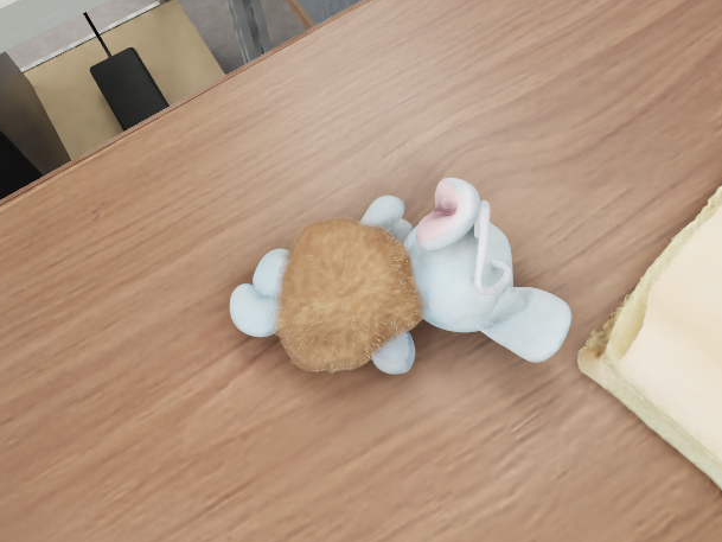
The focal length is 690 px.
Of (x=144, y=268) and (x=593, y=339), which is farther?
(x=144, y=268)

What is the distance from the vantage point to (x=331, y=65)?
263 millimetres

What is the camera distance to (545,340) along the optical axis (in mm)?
196

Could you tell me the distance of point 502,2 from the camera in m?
0.269

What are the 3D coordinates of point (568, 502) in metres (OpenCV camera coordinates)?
(0.061, 0.068, 0.202)

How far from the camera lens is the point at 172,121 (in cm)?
25.8

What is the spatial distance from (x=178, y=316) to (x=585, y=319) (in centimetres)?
13.4

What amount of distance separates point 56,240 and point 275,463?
112 millimetres

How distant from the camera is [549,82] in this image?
25.4 cm

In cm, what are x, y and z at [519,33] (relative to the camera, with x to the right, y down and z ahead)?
(6.1, -9.1, 26.3)

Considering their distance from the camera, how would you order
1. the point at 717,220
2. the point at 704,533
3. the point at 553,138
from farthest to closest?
the point at 553,138 → the point at 717,220 → the point at 704,533

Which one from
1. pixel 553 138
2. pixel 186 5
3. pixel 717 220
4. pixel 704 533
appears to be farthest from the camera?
pixel 186 5

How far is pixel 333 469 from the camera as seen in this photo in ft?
0.687

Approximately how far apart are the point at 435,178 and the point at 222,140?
80 mm

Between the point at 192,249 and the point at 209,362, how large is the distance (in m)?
0.041

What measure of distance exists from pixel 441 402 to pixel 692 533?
0.262 feet

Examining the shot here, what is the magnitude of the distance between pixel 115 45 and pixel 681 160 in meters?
0.798

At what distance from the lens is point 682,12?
0.262 metres

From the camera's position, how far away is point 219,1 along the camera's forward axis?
108.7 cm

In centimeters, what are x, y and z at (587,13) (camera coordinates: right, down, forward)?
(8.7, -9.9, 26.4)

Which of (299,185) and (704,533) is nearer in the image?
(704,533)

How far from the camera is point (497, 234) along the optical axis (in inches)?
8.11

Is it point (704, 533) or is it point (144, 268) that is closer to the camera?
point (704, 533)
